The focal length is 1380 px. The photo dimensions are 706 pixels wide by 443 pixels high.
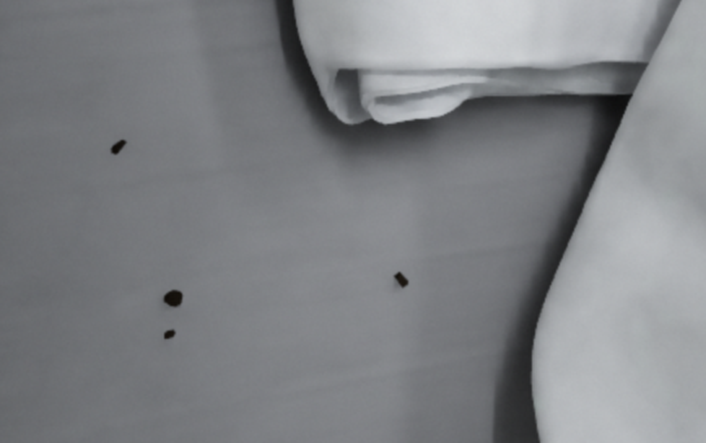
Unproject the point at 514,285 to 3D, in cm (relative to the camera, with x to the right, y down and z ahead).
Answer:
(3.4, 1.4, 29.1)

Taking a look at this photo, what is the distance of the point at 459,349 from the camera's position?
0.29m

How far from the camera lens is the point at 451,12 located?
0.796ft

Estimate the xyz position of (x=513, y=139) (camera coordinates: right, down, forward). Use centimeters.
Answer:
(3.3, -1.7, 28.3)

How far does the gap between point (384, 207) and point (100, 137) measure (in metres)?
0.06

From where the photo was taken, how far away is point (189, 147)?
26.5cm

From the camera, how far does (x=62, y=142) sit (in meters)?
0.26

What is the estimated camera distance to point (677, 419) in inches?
10.12

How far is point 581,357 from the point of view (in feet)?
0.86

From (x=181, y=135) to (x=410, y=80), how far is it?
4.7 centimetres

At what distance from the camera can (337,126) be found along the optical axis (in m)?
0.27

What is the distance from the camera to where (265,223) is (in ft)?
0.89

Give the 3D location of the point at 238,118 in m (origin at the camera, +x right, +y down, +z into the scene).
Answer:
(-0.021, -0.019, 0.266)

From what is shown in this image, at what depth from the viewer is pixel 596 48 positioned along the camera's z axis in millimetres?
261
